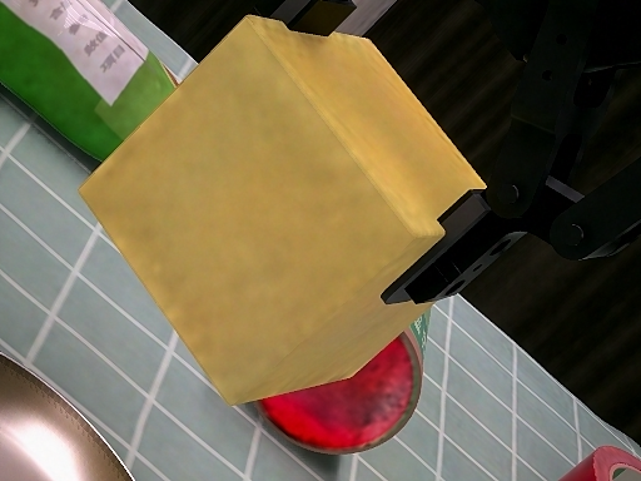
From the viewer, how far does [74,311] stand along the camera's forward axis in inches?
24.84

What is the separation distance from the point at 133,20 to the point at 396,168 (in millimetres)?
472

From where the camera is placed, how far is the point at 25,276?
24.51 inches

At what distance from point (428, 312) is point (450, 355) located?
0.162 m

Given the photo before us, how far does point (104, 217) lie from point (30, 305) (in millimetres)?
175

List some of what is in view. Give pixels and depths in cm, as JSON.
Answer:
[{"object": "yellow cube", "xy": [254, 223], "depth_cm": 42.5}]

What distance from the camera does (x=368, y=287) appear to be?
0.417 metres

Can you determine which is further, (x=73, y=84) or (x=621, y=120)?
(x=621, y=120)

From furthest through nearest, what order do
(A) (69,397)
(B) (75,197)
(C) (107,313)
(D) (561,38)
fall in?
(B) (75,197) > (C) (107,313) > (A) (69,397) > (D) (561,38)

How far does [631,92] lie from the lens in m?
1.196

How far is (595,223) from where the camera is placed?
0.402 metres

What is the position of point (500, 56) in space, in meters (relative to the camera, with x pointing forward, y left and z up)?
(1.281, -0.134, 0.137)

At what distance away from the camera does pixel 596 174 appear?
3.925ft

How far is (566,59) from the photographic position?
1.309 feet

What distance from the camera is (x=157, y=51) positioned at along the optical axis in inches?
34.19

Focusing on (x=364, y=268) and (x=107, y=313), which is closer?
(x=364, y=268)

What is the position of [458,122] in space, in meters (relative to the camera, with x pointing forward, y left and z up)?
(1.291, -0.104, 0.089)

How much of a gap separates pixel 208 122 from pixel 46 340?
19.5cm
